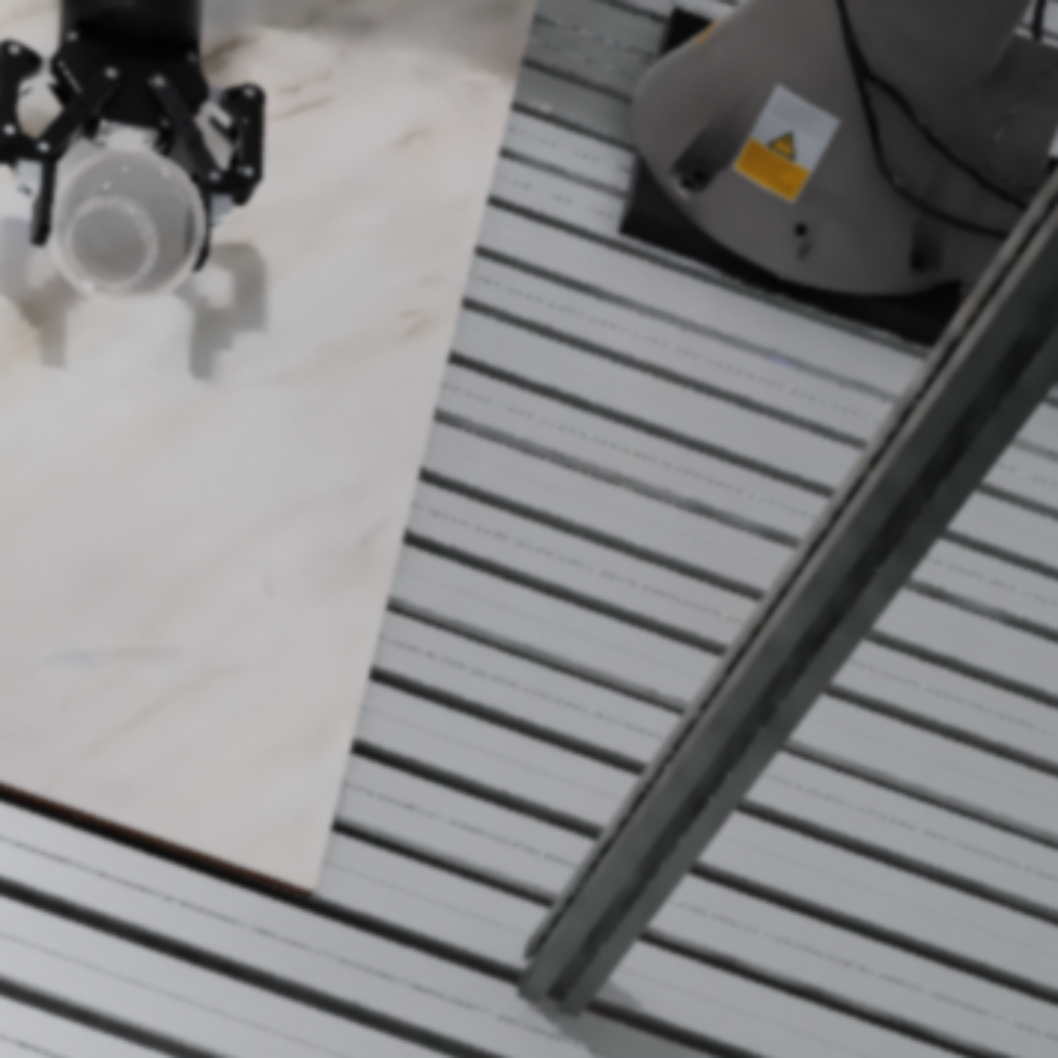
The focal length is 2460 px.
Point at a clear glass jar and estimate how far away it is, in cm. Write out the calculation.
Pixel: (132, 239)
Edge pixels: (57, 192), (196, 262)
Span in the image = √((196 − 57)² + (262 − 192)²) = 156 px
Actual span ≈ 7.6 cm
Depth = focal length × actual span / span in the image = 2460 × 7.6 / 156 = 119.8 cm
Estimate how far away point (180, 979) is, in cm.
106.4
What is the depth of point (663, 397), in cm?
136.7
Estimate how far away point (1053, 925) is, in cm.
119.2
